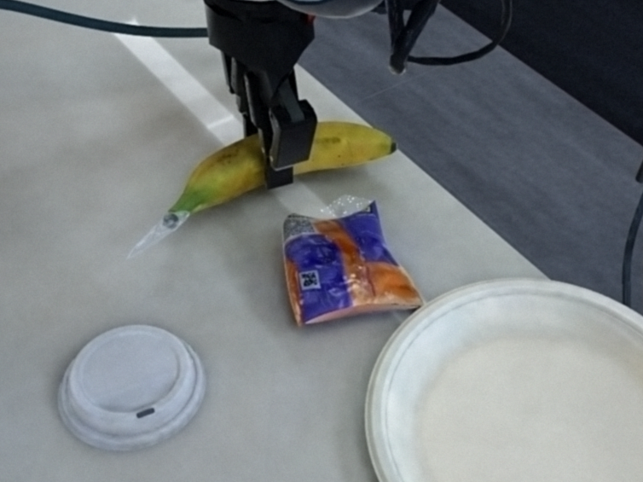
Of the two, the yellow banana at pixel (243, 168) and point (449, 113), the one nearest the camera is the yellow banana at pixel (243, 168).
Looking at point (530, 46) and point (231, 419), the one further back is point (530, 46).
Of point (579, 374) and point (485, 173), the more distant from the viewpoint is point (485, 173).
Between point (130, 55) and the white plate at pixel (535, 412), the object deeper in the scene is point (130, 55).
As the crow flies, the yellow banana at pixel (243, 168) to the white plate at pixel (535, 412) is 281 mm.
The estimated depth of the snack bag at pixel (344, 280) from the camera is 663 mm.
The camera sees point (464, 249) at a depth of 731 mm.
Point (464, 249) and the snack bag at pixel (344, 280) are 116 mm apart.
